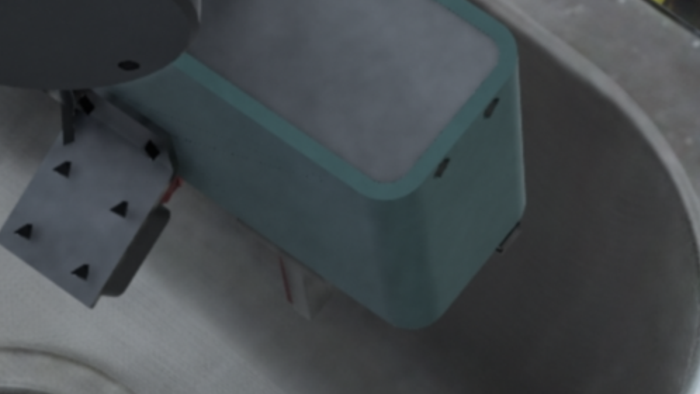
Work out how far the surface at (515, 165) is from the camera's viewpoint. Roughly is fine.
0.92 m.
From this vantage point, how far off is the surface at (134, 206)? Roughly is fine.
0.95 m.
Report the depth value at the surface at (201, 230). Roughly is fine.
1.36 m.
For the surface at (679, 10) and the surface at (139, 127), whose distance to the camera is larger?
The surface at (679, 10).
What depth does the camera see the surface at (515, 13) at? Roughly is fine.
1.21 m.
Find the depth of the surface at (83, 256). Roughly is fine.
0.95 m.
